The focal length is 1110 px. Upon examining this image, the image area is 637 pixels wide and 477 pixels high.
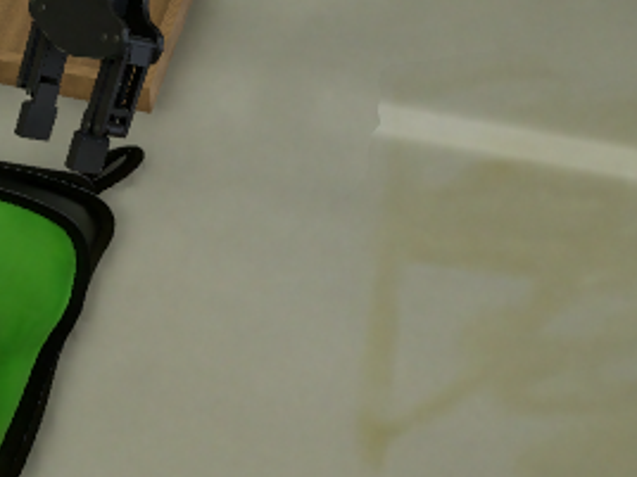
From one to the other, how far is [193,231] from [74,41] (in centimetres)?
17.1

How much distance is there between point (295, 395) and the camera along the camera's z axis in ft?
2.057

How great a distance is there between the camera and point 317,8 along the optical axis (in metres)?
0.797

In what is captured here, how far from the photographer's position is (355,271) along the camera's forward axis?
2.216 ft

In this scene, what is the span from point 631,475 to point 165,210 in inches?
12.34

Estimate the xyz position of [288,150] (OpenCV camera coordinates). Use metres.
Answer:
(-0.020, -0.058, 0.723)

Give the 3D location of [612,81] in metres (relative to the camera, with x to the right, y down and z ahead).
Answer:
(0.206, -0.110, 0.779)

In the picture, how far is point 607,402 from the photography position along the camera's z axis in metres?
0.641

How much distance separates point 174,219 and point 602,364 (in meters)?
0.271

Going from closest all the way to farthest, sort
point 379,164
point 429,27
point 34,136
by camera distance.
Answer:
point 34,136, point 379,164, point 429,27

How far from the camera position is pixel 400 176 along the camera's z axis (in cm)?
71.8

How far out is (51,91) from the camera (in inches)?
22.96

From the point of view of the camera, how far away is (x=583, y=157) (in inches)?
29.10

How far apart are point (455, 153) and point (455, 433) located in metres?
0.199

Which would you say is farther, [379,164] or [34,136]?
[379,164]

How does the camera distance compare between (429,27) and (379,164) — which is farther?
(429,27)

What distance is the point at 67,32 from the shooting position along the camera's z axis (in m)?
0.551

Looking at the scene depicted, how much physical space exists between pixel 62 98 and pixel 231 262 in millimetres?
171

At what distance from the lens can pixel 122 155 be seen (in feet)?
2.314

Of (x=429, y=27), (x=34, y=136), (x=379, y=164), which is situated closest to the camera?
(x=34, y=136)

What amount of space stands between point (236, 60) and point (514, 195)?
21.2 centimetres

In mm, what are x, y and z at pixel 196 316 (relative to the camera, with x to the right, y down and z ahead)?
(-72, 46, 649)
